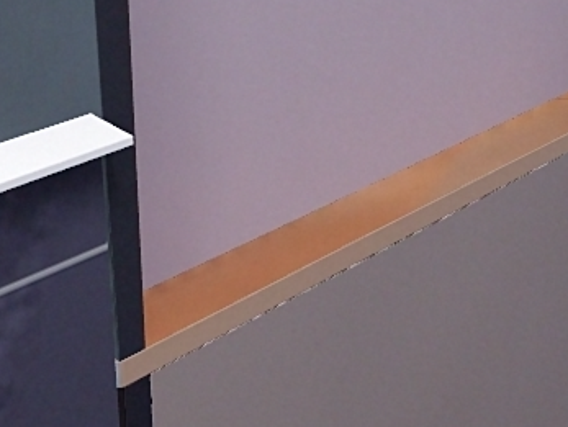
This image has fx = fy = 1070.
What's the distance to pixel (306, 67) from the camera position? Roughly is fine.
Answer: Roughly 17in.
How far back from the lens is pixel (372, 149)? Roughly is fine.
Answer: Roughly 19in.
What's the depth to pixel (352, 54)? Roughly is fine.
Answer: Roughly 18in.
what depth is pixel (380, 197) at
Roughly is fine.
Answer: Roughly 19in.
